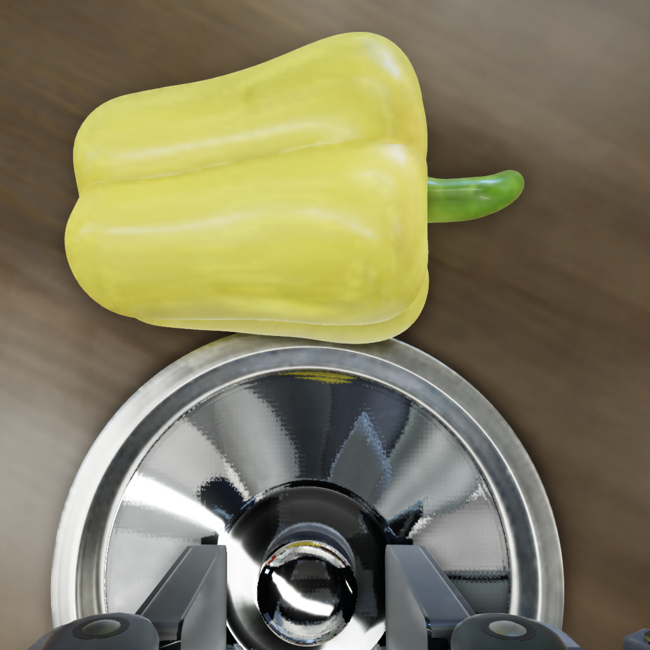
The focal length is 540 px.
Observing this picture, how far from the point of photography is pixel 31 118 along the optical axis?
0.117 m

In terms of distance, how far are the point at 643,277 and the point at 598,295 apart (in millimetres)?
10

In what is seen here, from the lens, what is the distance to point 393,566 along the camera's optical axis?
0.306 ft

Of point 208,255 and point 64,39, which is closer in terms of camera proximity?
point 208,255

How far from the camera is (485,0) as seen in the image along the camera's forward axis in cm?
12.3

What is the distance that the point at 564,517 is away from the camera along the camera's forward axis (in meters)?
0.110

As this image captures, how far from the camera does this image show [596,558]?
0.358 feet

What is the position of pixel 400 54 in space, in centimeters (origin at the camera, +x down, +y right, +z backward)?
(-3.8, 1.0, -7.6)

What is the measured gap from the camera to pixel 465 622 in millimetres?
61

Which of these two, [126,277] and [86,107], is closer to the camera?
[126,277]

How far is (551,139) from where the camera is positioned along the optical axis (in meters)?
0.120

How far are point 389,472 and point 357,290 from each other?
48mm

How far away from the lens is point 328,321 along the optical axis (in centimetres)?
8.1

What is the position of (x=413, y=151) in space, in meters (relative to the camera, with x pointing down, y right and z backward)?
(-0.023, 0.012, -0.073)

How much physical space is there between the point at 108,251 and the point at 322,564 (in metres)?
0.063

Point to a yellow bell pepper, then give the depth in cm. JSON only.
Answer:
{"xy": [295, 179], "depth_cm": 7.1}

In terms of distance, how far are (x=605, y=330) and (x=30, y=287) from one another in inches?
4.76
